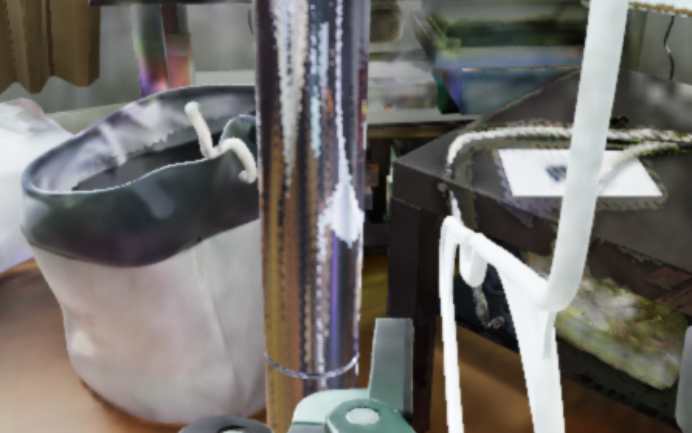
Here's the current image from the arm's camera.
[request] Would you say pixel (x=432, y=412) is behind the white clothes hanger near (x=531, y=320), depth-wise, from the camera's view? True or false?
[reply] True
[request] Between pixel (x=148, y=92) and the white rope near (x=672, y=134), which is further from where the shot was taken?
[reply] Pixel (x=148, y=92)
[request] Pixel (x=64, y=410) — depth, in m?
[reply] About 1.263 m
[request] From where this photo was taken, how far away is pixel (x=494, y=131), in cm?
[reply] About 106.1 cm
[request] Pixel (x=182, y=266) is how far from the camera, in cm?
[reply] About 107.4 cm
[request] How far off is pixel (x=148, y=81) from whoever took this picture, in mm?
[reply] About 1465 mm
